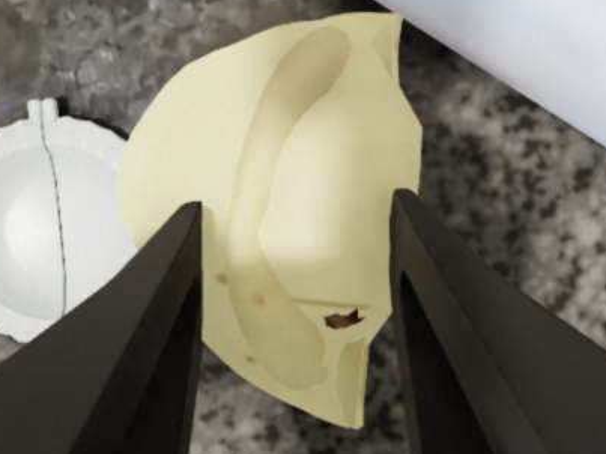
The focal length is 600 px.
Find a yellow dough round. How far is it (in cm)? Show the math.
Pixel: (318, 160)
Endpoints: (227, 365), (302, 21)
Size in the image = √((302 − 227)² + (365 − 21)²) = 352 px
True size ≈ 6.6 cm
Distance = focal length × true size / size in the image = 600 × 6.6 / 352 = 11.2 cm
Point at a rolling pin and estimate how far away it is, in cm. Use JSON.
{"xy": [558, 6], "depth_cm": 16.1}
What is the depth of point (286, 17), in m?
0.206
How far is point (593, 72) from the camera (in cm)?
16.6
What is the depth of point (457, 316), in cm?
7.0
